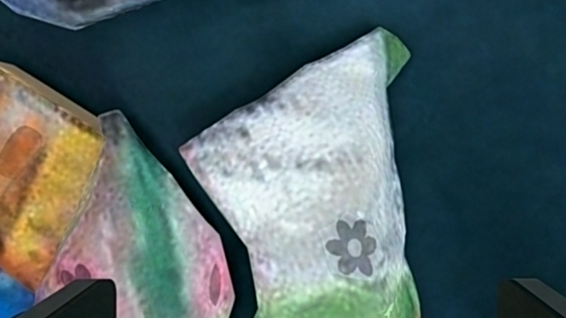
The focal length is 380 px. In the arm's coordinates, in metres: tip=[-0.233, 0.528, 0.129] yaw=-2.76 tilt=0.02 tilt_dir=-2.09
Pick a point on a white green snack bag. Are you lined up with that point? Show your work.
White green snack bag: at (312, 241)
Where the gripper would land: (306, 244)
Gap right in the image ≈ 0.002 m
Gap up in the image ≈ 0.001 m
Image right, in the arm's axes = (cos(yaw), sin(yaw)) = (cos(-2.76), sin(-2.76)) = (-0.928, -0.372)
Image up, in the arm's axes = (-sin(yaw), cos(yaw)) = (0.372, -0.928)
Move = gap right × image right + gap up × image up = 0.002 × (-0.928, -0.372) + 0.001 × (0.372, -0.928) = (-0.001, -0.002) m
Target = tip + move = (-0.233, 0.528) + (-0.001, -0.002) = (-0.234, 0.526) m
Length of the move = √((-0.001)² + (-0.002)²) = 0.002 m
Lined up (within 0.02 m)? 0.002 < 0.02, so yes
